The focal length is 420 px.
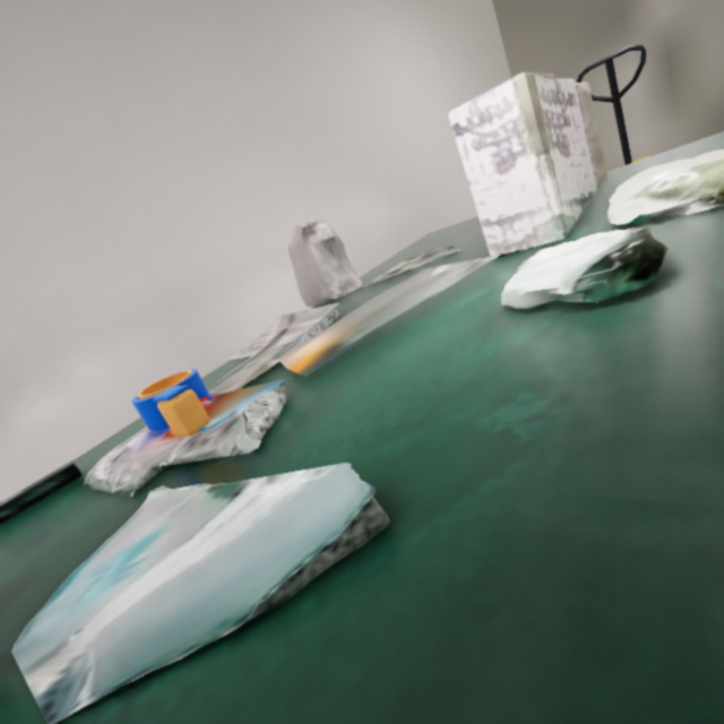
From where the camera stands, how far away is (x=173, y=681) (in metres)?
0.238

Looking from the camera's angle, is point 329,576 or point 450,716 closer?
point 450,716

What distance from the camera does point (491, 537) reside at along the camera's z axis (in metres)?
0.242

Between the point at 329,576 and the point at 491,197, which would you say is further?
the point at 491,197

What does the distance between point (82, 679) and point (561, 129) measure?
3.541 ft

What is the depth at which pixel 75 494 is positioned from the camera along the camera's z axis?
581 millimetres

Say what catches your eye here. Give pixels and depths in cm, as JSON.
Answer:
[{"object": "crumpled plastic bag", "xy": [619, 265], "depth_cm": 45.2}, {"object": "long black bar", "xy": [7, 511], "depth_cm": 59.3}]

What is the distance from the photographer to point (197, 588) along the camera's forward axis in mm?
281

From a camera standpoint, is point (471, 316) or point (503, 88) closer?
point (471, 316)

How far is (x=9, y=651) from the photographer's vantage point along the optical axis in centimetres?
32.2

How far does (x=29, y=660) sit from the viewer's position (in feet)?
0.988

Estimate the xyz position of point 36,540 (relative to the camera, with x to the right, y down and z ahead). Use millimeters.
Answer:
(-379, 207, 493)

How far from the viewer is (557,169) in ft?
2.619

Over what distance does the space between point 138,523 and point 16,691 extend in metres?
0.128

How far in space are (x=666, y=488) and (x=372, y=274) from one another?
120.7 cm

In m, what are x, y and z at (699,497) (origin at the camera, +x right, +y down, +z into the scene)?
(0.171, 0.068, 0.214)

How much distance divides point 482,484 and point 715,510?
0.121m

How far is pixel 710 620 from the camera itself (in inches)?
6.51
